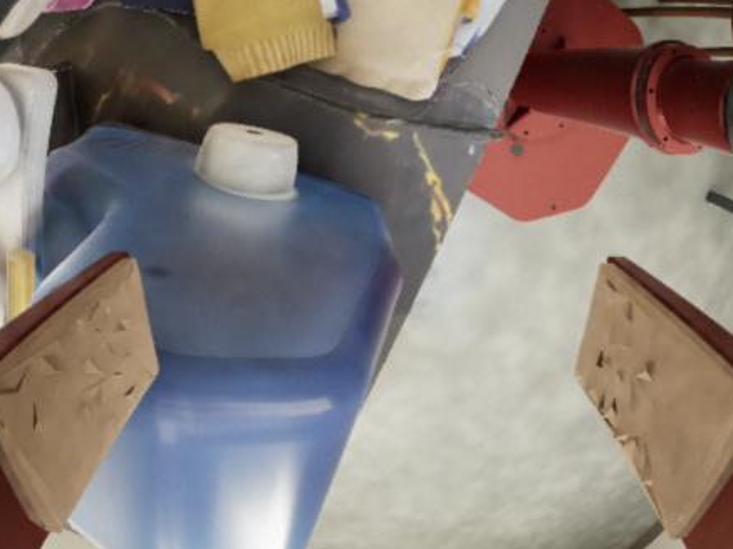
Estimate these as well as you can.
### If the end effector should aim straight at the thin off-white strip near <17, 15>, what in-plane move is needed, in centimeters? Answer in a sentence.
Relative to where the gripper currently aims, the thin off-white strip near <17, 15> lies 26.3 cm left and 13.0 cm up.

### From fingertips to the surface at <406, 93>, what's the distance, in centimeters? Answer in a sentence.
Measured from the fingertips, the surface at <406, 93> is 31.0 cm away.

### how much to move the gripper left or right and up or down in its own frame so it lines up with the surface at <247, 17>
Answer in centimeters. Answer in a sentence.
To line the gripper up with the surface at <247, 17> in its own frame, it should move 8.4 cm left and 9.7 cm up.

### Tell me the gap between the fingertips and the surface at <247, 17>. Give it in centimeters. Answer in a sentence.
The surface at <247, 17> sits 28.9 cm from the gripper's fingertips.

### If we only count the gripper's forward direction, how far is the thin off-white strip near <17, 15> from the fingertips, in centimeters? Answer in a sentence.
Ignoring sideways offset, the thin off-white strip near <17, 15> is ahead of the fingertips along the gripper's axis by 22.5 cm.

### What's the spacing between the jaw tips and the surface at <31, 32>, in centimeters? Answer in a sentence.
Right now, the surface at <31, 32> is 44.8 cm from the gripper tips.

